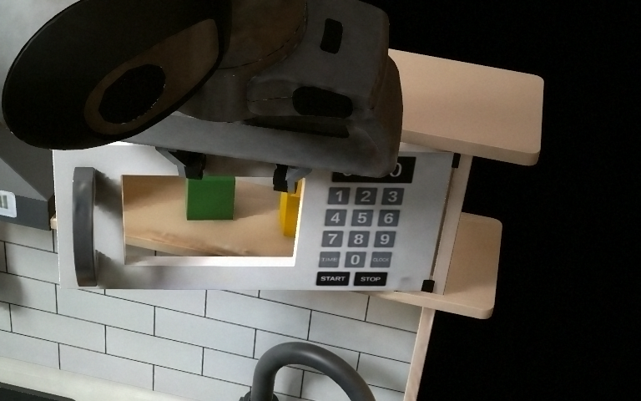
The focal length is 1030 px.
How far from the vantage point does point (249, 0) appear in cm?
46.8

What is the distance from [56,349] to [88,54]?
0.669 m

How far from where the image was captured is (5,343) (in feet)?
3.369

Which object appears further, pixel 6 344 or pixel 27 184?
pixel 6 344

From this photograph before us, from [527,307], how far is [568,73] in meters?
0.429

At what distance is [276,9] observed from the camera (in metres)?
0.494

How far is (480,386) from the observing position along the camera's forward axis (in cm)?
186.3

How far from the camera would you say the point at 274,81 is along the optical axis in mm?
516

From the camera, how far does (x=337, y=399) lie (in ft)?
3.196

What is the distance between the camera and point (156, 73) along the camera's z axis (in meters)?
0.432

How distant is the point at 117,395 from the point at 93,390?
0.082 feet

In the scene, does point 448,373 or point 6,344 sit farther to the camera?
point 448,373

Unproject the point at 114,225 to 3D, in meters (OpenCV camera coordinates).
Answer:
(-0.141, 0.017, 0.702)

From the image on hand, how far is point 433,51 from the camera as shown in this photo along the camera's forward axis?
5.092 feet

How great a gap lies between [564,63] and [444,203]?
89.7 centimetres

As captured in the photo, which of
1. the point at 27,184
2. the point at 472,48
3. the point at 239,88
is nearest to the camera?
the point at 239,88

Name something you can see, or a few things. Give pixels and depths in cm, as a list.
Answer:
- faucet (283, 355): 89.6 cm

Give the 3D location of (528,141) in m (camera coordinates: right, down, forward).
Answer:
(0.141, -0.040, 0.695)
